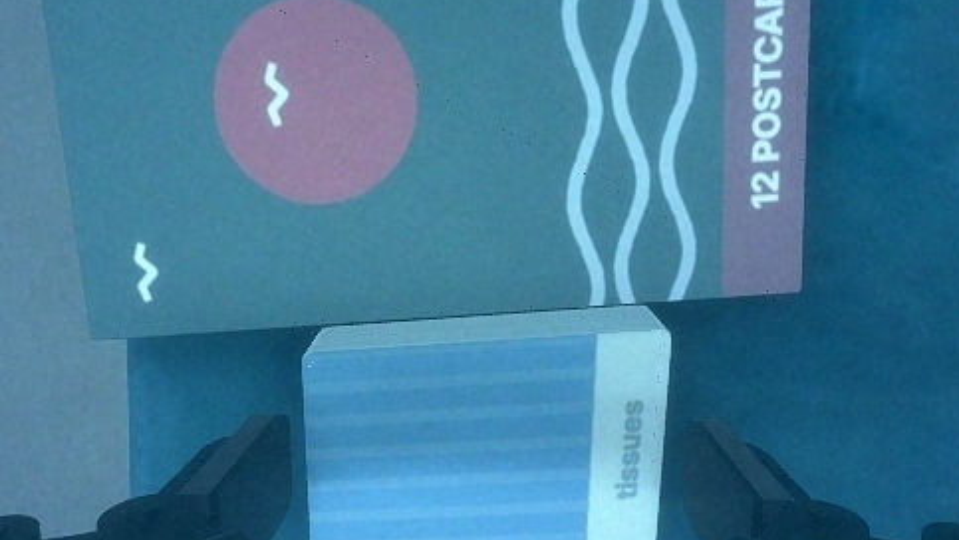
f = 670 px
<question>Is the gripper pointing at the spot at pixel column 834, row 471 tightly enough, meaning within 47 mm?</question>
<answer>No</answer>
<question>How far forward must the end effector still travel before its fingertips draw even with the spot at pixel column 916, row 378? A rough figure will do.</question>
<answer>Roughly 2 cm</answer>
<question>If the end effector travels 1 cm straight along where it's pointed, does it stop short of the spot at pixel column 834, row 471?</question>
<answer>Yes</answer>
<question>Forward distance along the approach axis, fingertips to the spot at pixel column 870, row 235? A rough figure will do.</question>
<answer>Roughly 2 cm</answer>
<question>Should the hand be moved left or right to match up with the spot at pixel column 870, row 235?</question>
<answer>Right</answer>
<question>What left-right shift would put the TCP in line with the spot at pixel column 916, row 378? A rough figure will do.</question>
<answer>Right by 11 cm</answer>
